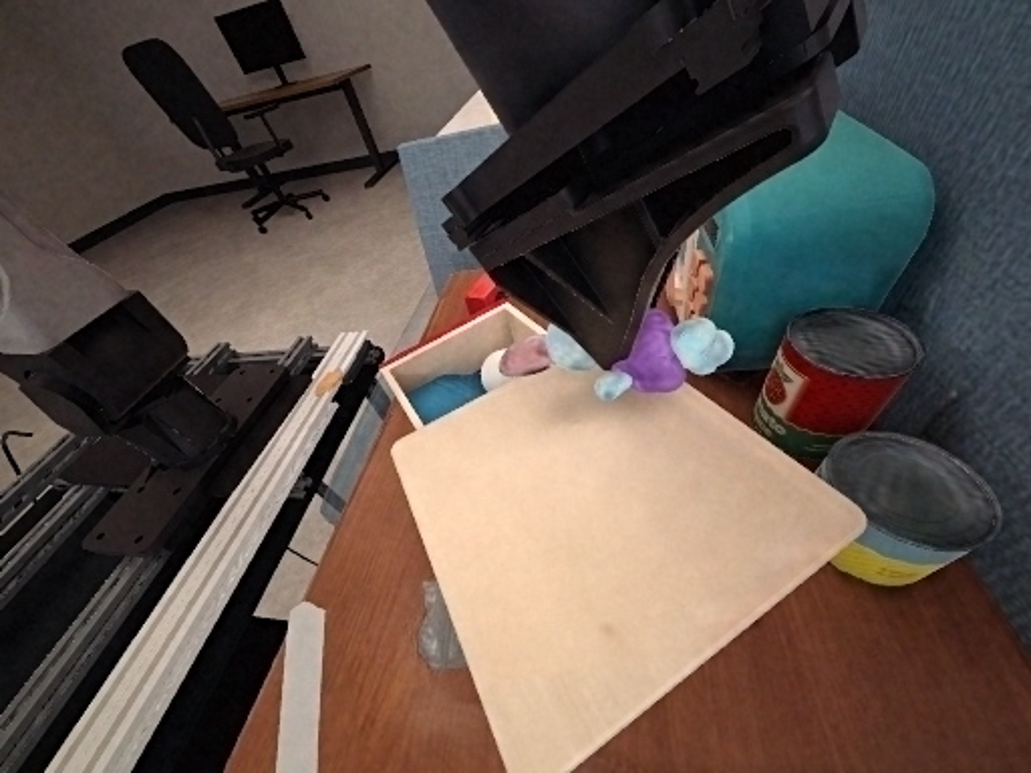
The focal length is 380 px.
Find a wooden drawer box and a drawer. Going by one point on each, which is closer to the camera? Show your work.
Wooden drawer box: at (651, 522), depth ≈ 14.9 cm
Drawer: at (446, 353), depth ≈ 29.1 cm
Comparison: 14.9 < 29.1
Closer: wooden drawer box
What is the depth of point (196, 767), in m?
0.356
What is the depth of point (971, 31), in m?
0.196
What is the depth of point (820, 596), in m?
0.204
